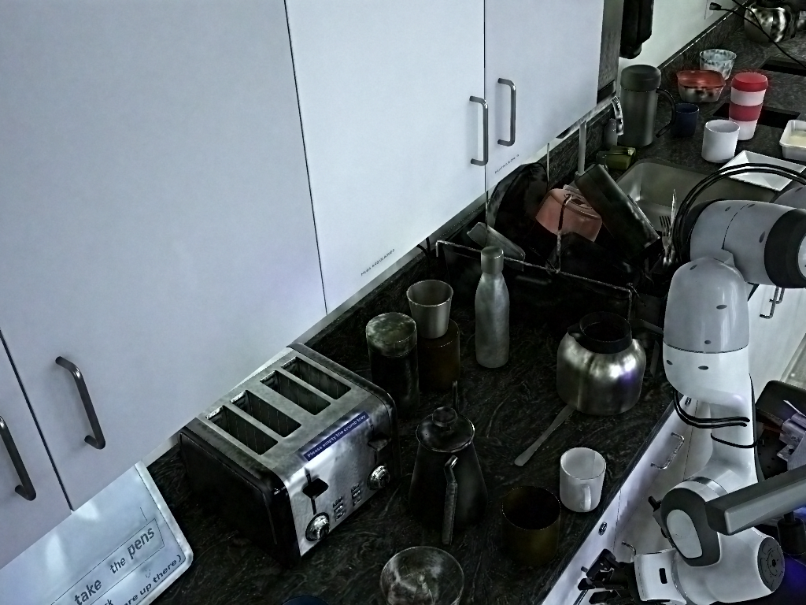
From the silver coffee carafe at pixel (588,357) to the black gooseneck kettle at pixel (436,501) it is 1.3 feet.
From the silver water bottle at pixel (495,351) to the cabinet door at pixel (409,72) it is 2.4 feet.
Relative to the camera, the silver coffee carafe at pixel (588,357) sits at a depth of 5.2 feet.
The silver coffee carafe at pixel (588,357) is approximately 0.7 feet in width.
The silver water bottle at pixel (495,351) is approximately 0.2 feet in width.
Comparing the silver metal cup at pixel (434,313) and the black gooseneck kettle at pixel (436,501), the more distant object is the silver metal cup.
